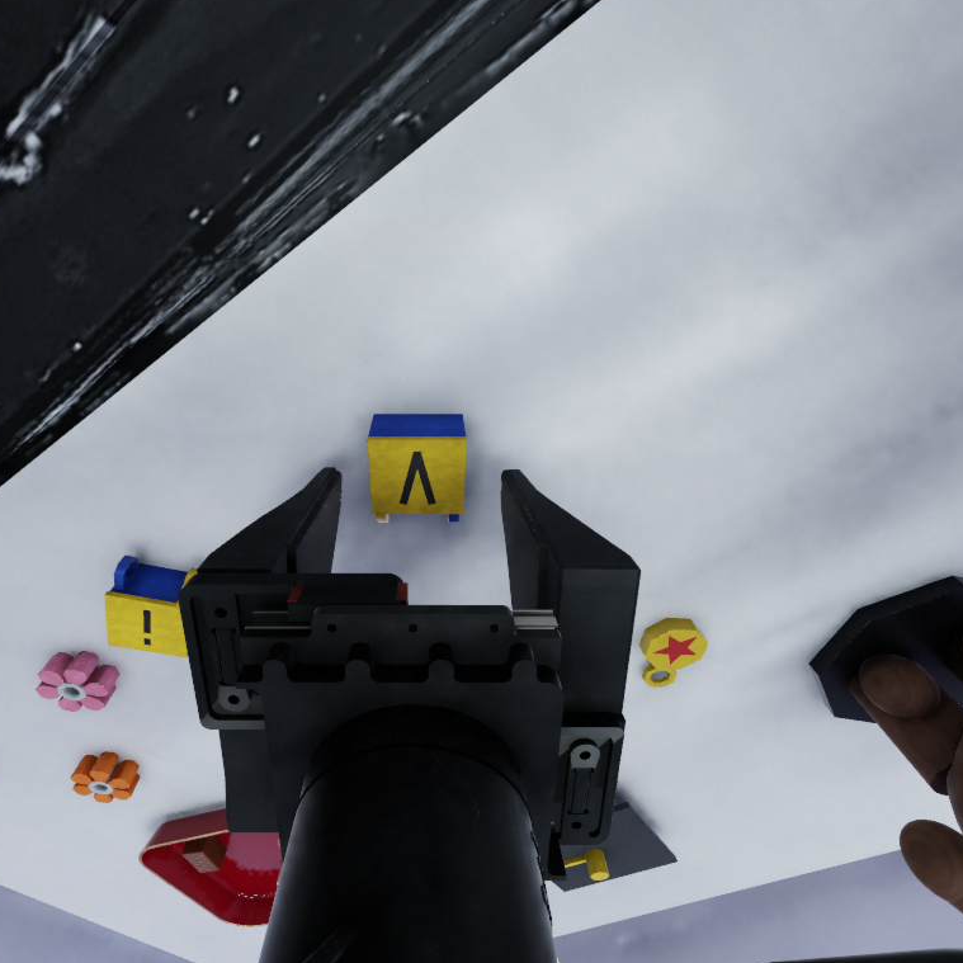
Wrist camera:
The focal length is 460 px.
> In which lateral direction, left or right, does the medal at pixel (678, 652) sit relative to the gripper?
Right
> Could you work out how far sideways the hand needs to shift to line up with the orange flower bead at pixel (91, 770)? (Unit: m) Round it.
Left 0.24 meters
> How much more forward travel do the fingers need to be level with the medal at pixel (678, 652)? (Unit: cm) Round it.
4 centimeters
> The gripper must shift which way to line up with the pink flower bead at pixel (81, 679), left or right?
Left
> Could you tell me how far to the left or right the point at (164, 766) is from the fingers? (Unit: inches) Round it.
Left 8 inches
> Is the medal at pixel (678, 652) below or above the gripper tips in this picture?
Below
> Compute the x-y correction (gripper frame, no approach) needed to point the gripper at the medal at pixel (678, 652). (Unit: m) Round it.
Right 0.16 meters; down 0.13 meters
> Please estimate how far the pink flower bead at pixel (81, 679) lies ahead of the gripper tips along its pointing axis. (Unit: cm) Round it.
4 centimeters
